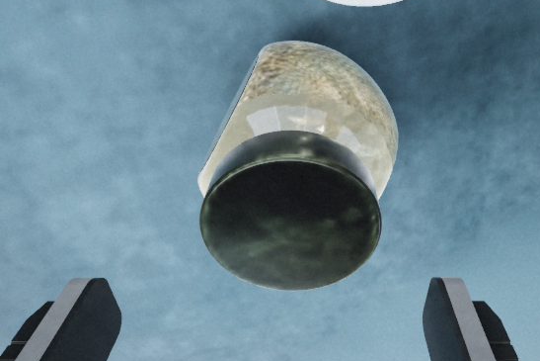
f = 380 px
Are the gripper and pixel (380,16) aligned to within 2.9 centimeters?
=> No.
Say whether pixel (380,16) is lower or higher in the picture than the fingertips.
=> Pixel (380,16) is higher in the picture.
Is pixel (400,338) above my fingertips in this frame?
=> No.
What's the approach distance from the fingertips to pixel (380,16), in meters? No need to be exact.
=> Pixel (380,16) is 0.13 meters ahead.
